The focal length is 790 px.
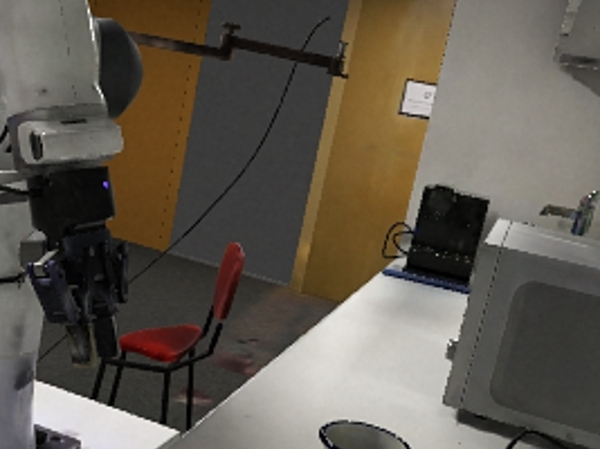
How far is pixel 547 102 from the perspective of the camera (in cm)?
237.7

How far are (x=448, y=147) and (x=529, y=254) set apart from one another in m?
1.41

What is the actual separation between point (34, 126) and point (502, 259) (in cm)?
68.8

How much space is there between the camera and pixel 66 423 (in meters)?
1.20

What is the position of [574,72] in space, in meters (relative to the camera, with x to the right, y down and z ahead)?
(0.774, -0.428, 2.352)

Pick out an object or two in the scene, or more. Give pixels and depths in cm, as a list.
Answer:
- red chair (225, 286): 247.3 cm
- grey microwave (589, 362): 107.3 cm

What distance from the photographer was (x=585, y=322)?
42.13 inches

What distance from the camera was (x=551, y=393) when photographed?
108.9cm

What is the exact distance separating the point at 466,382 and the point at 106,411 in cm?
57.7

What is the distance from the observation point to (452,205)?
2177 millimetres

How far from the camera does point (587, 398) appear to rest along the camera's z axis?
107.7 cm

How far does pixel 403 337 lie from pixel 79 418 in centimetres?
63.5

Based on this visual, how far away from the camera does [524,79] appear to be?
7.832ft

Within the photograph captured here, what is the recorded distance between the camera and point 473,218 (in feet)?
7.23

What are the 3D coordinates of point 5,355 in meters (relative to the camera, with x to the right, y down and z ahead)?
(-0.365, 0.163, 0.943)
